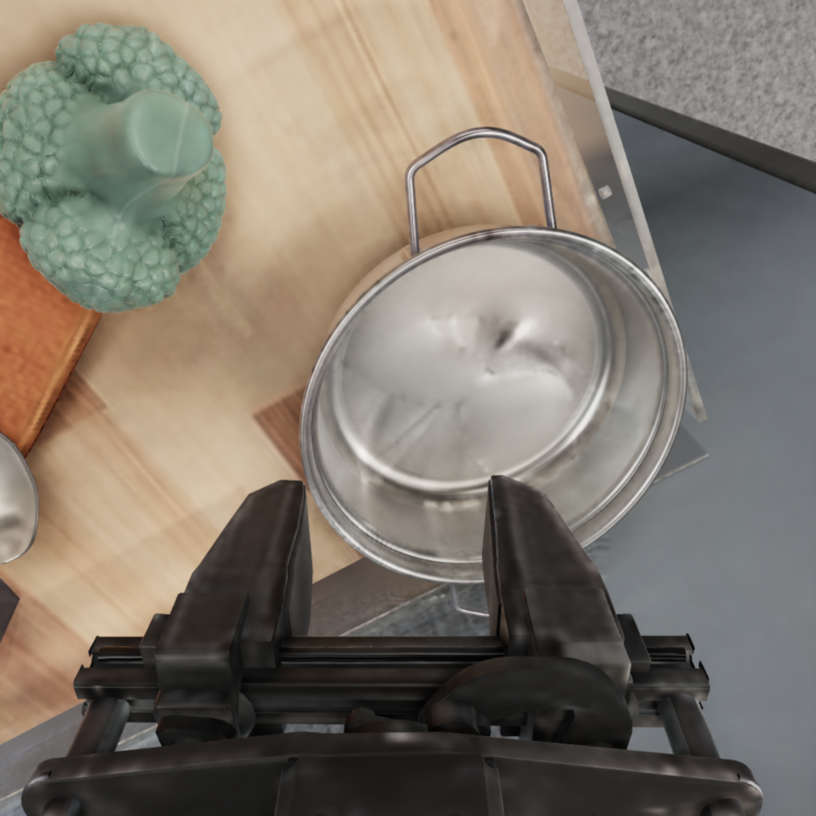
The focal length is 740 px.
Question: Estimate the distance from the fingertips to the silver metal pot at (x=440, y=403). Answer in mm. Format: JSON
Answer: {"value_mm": 64}

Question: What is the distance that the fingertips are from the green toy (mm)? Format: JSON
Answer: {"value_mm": 87}

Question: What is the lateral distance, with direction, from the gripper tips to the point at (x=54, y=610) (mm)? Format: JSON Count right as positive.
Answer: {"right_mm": -111}

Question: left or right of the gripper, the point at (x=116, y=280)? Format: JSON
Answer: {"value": "left"}

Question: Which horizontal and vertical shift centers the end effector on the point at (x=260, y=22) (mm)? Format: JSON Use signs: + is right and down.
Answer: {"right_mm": -30, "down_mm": -95}

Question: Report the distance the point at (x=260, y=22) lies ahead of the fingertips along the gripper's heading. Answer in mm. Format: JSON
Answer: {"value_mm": 52}

